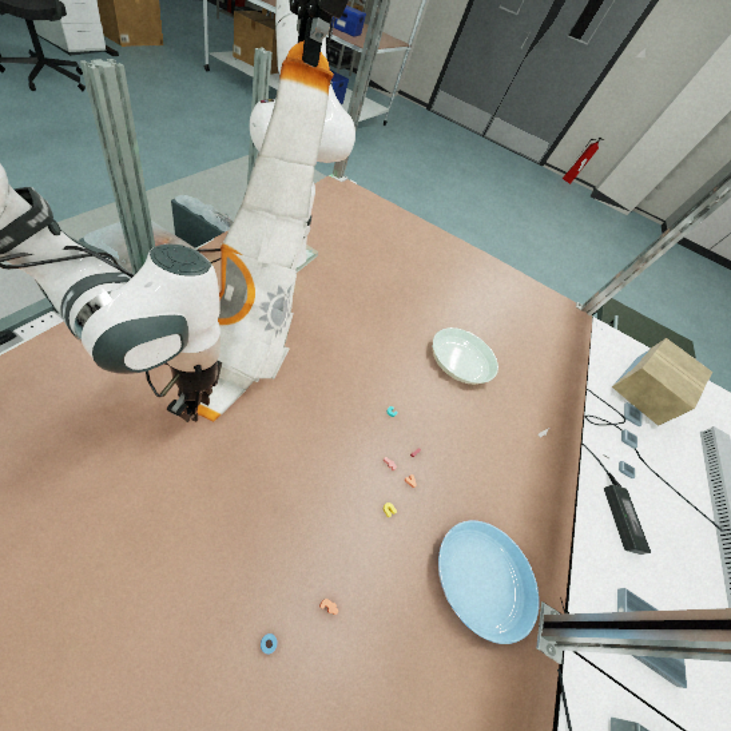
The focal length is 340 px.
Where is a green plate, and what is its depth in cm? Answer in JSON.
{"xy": [464, 358], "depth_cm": 100.5}
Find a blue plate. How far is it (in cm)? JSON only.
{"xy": [485, 567], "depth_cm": 67.2}
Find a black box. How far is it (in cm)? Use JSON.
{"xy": [624, 508], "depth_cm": 81.2}
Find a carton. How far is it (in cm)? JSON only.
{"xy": [651, 385], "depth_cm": 100.7}
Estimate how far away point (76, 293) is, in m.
0.394
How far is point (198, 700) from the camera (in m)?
0.479
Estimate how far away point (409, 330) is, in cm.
102.7
